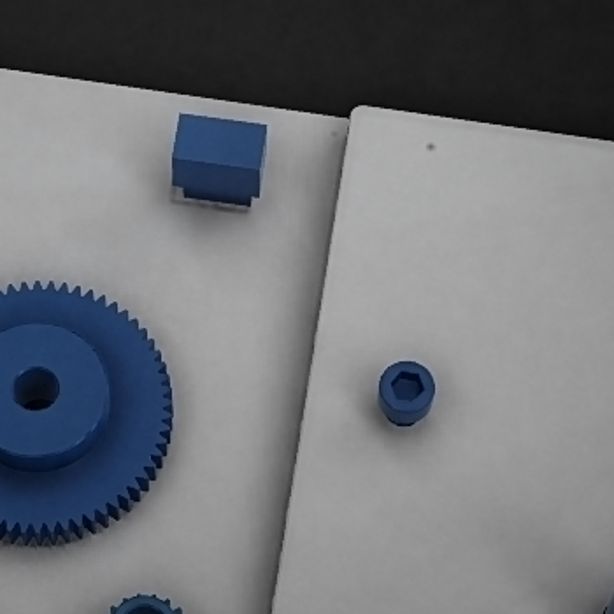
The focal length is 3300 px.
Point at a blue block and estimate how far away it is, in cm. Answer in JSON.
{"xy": [218, 153], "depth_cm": 77.6}
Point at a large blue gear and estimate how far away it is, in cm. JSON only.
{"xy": [65, 465], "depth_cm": 76.1}
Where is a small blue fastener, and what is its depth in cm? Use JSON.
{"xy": [406, 393], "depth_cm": 75.2}
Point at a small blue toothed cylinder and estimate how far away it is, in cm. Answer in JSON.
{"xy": [137, 611], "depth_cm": 73.9}
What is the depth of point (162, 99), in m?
0.811
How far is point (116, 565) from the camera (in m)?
0.761
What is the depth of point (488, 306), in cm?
77.2
